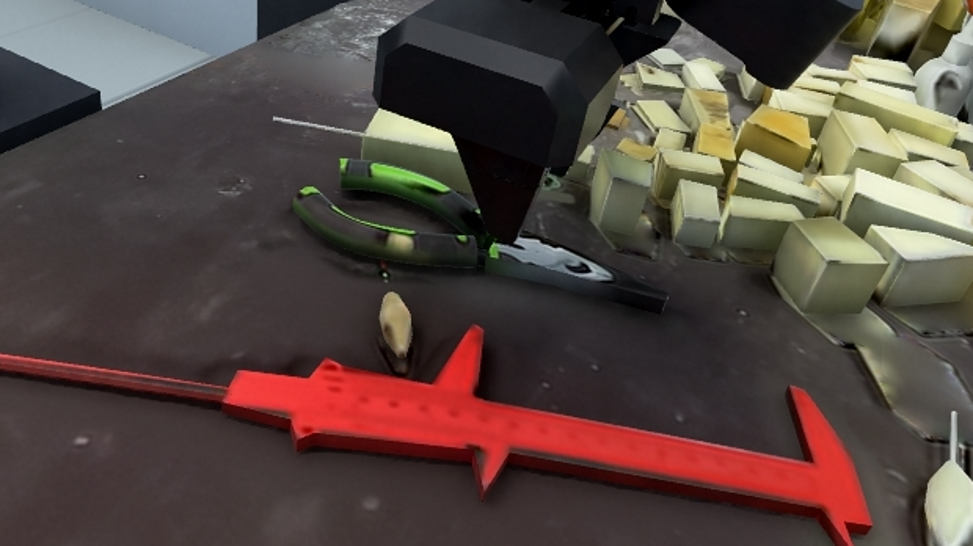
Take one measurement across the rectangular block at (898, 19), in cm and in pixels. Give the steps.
Actual span ≈ 3.7 cm
Edges: (881, 11), (925, 33)
Apparent span = √((925 − 881)² + (33 − 11)²) = 49 px
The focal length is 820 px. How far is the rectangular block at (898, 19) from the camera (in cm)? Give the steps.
Depth = focal length × actual span / apparent span = 820 × 3.7 / 49 = 61.9 cm
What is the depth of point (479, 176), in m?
0.29
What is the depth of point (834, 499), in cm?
25.9
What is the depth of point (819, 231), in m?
0.35
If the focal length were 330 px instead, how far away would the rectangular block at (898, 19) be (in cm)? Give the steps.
Depth = focal length × actual span / apparent span = 330 × 3.7 / 49 = 24.9 cm
